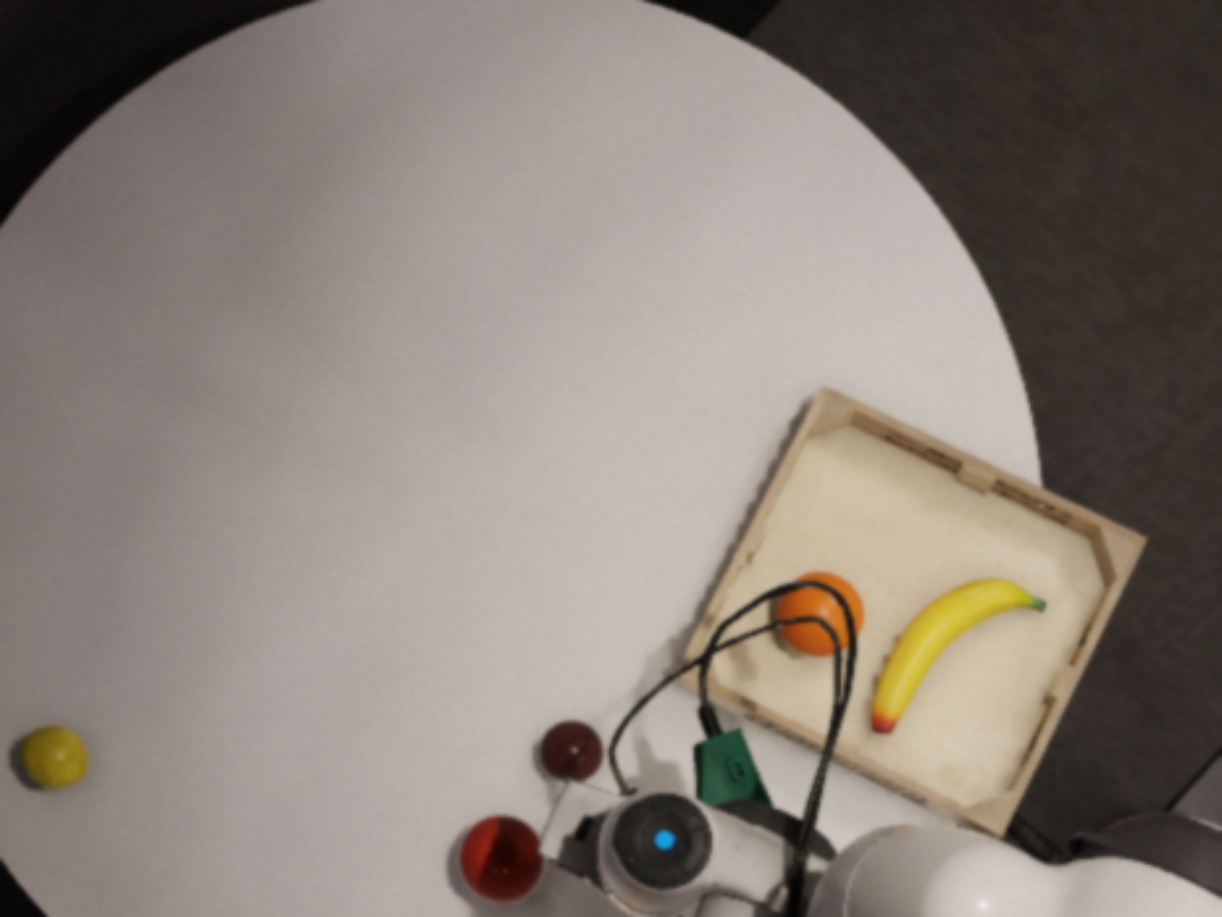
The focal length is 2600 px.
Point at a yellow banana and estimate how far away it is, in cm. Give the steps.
Pixel: (1005, 595)
Edge pixels: (872, 698), (1015, 583)
Span in the image = √((1015 − 872)² + (698 − 583)²) = 184 px
Real span ≈ 15.5 cm
Depth = focal length × real span / span in the image = 2600 × 15.5 / 184 = 219.0 cm
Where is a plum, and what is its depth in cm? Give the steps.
Pixel: (576, 760)
Edge pixels: (538, 750), (604, 750)
Span in the image = 604 − 538 = 66 px
Real span ≈ 5.5 cm
Depth = focal length × real span / span in the image = 2600 × 5.5 / 66 = 216.7 cm
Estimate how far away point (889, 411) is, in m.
2.263
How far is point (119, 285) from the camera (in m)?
2.338
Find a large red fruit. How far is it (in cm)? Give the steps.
Pixel: (503, 878)
Edge pixels: (470, 828), (533, 890)
Span in the image = √((533 − 470)² + (890 − 828)²) = 88 px
Real span ≈ 7.3 cm
Depth = focal length × real span / span in the image = 2600 × 7.3 / 88 = 215.7 cm
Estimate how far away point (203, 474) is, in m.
2.299
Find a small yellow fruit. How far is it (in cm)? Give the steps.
Pixel: (48, 744)
Edge pixels: (21, 756), (86, 756)
Span in the image = 86 − 21 = 65 px
Real span ≈ 5.5 cm
Depth = focal length × real span / span in the image = 2600 × 5.5 / 65 = 220.0 cm
